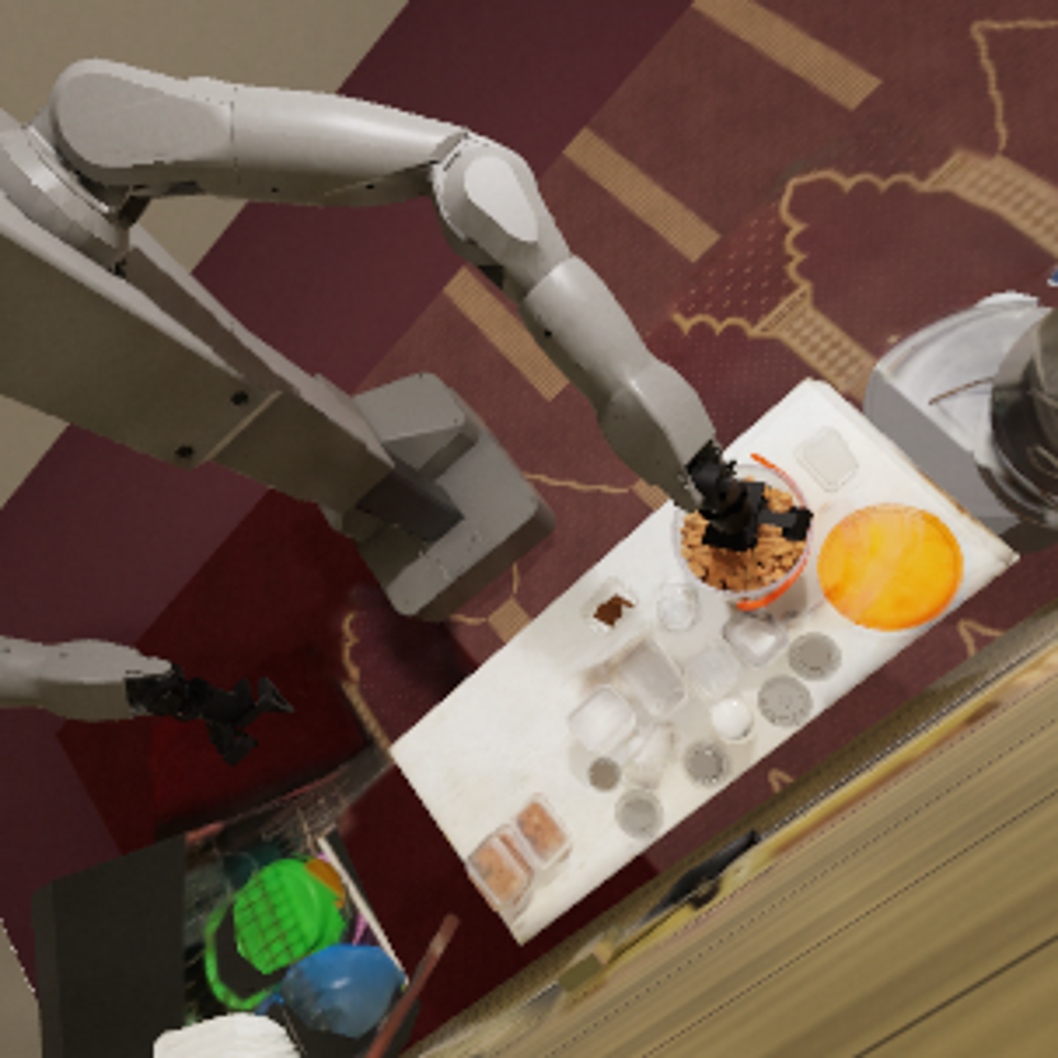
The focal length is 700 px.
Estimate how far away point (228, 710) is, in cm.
114.3
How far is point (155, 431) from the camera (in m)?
0.994
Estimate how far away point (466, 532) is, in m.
1.909
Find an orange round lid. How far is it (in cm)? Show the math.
Position in the image: (857, 577)
Edge pixels: (890, 503), (890, 631)
Span in the image = 631 - 503 = 128 px
True span: about 20.8 cm
Depth = focal length * true span / span in the image = 700 * 20.8 / 128 = 113.8 cm
